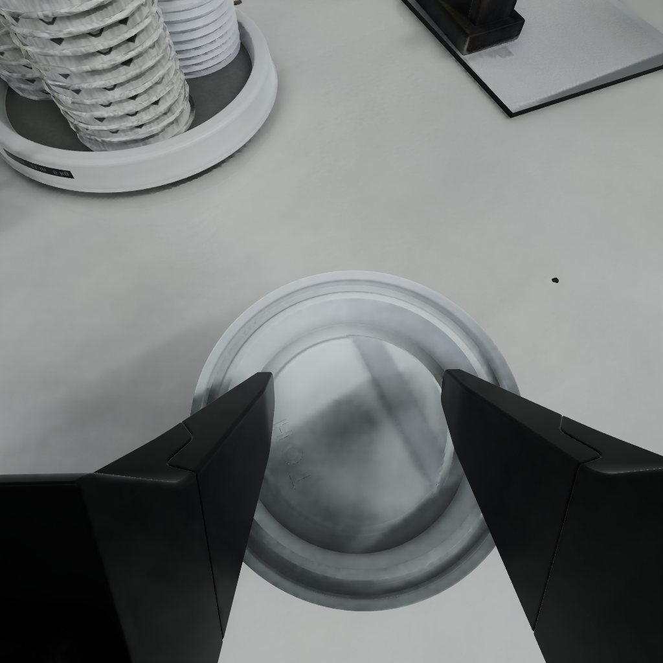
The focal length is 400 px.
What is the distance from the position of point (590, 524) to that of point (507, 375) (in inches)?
2.45

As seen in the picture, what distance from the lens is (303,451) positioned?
12.2cm

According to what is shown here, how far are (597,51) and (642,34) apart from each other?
57mm

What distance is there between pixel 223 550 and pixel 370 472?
58 millimetres

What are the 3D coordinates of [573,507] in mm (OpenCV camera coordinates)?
(36, 26, 60)

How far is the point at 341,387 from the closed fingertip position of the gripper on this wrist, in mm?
20

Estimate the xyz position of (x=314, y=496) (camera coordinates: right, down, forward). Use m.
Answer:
(-0.005, 0.048, 0.116)

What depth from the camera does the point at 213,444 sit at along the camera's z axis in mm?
66

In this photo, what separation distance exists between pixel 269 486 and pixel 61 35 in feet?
0.864

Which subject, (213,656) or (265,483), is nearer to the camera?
(213,656)

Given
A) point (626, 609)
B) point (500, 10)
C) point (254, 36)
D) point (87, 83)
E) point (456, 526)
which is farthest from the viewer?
point (500, 10)

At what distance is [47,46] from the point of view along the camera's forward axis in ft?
0.749

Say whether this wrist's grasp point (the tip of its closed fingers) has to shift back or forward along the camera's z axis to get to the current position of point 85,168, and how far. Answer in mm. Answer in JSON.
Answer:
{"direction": "forward", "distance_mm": 161}

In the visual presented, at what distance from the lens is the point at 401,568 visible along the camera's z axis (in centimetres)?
9.8

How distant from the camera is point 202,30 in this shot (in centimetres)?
30.5

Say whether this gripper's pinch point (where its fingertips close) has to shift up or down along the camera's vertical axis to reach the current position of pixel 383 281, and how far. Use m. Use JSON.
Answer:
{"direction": "up", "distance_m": 0.032}

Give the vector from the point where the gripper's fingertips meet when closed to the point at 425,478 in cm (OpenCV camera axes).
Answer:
(2.0, 2.7, 0.8)

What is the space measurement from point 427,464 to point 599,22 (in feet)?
1.616

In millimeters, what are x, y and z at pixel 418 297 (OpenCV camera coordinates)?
(28, -11, 131)

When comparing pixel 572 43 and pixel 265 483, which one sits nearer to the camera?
pixel 265 483

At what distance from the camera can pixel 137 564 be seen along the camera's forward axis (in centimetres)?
4.4

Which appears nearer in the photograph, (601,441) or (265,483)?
(601,441)

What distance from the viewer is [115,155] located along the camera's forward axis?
0.272 meters

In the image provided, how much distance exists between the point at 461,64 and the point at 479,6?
0.138ft

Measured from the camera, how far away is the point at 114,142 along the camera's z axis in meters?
0.279

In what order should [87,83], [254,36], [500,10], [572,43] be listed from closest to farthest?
1. [87,83]
2. [254,36]
3. [500,10]
4. [572,43]

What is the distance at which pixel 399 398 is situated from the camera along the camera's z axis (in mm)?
125
